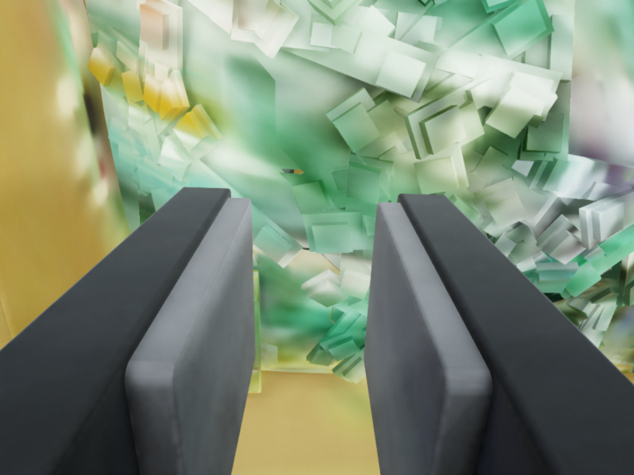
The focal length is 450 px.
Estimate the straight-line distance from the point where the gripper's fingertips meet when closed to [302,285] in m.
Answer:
0.05

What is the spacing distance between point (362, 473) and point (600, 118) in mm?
101

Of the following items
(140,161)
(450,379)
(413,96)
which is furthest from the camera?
(140,161)

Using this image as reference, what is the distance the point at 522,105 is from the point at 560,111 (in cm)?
1.1

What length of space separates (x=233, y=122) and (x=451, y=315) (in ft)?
0.26

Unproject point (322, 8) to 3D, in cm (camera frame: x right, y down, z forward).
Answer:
(0.1, -4.2, 8.2)

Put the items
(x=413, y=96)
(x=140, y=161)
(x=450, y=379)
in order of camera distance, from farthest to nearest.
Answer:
(x=140, y=161) → (x=413, y=96) → (x=450, y=379)

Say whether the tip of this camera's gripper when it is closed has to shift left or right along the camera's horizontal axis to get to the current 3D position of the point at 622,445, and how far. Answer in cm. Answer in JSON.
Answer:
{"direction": "right", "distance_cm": 1.6}

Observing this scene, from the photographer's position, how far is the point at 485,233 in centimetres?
9.9

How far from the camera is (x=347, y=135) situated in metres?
0.09

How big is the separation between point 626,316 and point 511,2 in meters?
0.11

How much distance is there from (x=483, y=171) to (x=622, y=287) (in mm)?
63

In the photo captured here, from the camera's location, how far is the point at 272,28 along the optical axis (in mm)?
83

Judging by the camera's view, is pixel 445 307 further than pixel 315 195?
No

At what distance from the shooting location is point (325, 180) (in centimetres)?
10.0

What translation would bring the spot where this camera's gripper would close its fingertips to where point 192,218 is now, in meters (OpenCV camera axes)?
(-0.013, -0.009, -0.016)

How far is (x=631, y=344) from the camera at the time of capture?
0.14m

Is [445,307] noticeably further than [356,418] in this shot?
No

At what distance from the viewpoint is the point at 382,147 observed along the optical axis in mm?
91

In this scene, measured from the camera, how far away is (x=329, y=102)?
0.09 m

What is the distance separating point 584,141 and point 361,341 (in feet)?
0.25

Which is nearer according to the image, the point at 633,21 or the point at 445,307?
the point at 445,307

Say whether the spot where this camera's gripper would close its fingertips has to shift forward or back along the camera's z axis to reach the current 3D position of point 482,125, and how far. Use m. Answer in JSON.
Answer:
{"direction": "forward", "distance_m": 0.021}

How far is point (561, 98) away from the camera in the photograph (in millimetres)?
86

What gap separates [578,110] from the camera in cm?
9.2

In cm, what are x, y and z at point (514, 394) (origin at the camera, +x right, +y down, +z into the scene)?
(1.1, 0.9, 2.6)

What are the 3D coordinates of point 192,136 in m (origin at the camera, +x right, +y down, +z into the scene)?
(-0.029, -0.023, 0.103)
